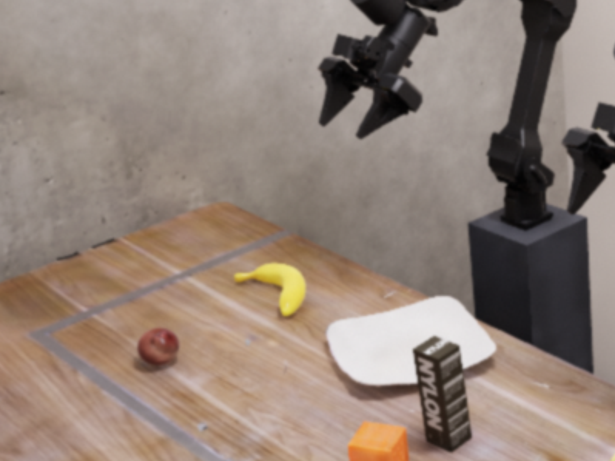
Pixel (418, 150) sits two hundred seventy-six centimetres from the camera.
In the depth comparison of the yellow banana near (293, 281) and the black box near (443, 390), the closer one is the black box.
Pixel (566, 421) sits one hundred seventy centimetres from the camera.
